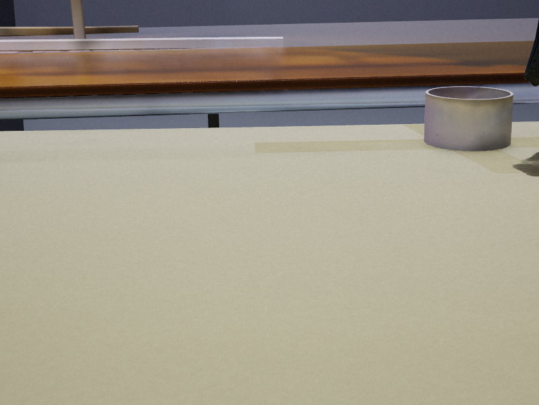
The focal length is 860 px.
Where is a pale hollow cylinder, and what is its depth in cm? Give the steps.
Location: (479, 122)
Edges: (424, 117), (512, 119)
Apparent size = √((512 − 424)² + (119 − 117)²) = 88 px
Physical size ≈ 8.1 cm
Depth = focal length × physical size ÷ apparent size = 860 × 8.1 ÷ 88 = 79.2 cm
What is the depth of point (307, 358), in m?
0.387
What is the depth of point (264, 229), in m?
0.571
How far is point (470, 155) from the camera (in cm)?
77.5
